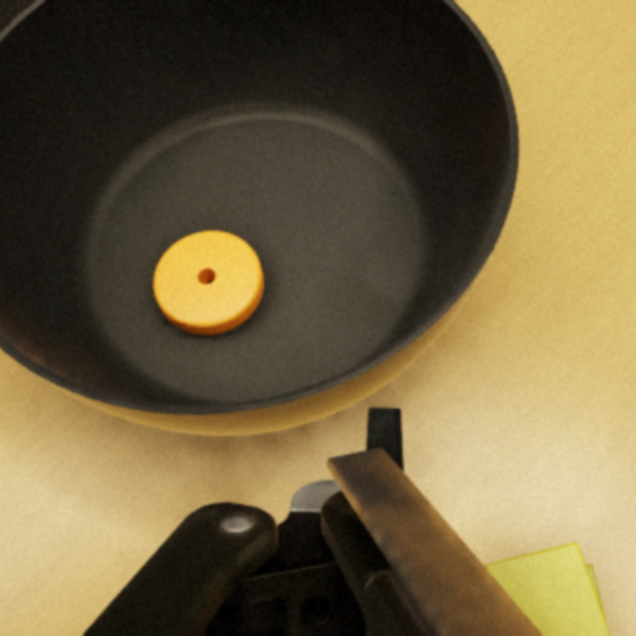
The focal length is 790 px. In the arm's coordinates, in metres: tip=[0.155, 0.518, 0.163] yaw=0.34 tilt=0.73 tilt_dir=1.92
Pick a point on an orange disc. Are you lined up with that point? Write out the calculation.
Orange disc: at (223, 309)
Going straight down, the gripper lands at: (475, 524)
Offset right in the image: about -0.084 m
Offset up in the image: about 0.067 m
Image right, in the arm's axes = (cos(yaw), sin(yaw)) = (cos(0.34), sin(0.34)) = (0.943, 0.333)
Image up, in the arm's axes = (-sin(yaw), cos(yaw)) = (-0.333, 0.943)
Move = offset right * image right + offset up * image up = -0.084 * (0.943, 0.333) + 0.067 * (-0.333, 0.943) = (-0.102, 0.035) m
Target = tip + move = (0.155, 0.518) + (-0.102, 0.035) = (0.053, 0.553) m
Distance to move = sqrt((-0.102)^2 + 0.035^2) = 0.108 m
Lined up (within 0.02 m)? 0.108 >= 0.02, so no
